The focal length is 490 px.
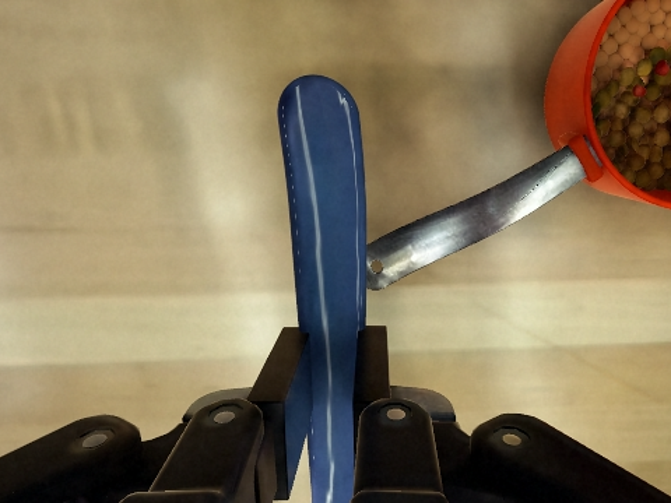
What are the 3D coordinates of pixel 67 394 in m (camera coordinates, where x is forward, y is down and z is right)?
(0.205, 0.057, -0.106)

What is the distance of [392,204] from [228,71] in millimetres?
74

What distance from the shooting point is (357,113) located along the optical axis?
0.345 ft

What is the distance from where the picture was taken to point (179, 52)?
17.5 cm

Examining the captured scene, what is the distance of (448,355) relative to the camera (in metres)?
0.191

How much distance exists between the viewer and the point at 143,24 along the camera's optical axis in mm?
173

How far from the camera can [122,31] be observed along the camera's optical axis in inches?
6.87

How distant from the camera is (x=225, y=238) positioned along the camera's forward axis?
7.37 inches

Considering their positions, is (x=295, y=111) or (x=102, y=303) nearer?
(x=295, y=111)

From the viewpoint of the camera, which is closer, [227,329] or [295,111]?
[295,111]

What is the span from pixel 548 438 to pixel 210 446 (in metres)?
0.050

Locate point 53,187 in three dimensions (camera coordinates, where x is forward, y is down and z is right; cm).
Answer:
(18.8, -2.3, -10.2)

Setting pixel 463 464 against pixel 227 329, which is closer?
pixel 463 464

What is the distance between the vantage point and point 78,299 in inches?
7.73

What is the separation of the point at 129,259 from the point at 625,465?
21.7cm

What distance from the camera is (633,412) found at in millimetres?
191

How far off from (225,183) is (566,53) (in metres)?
0.124
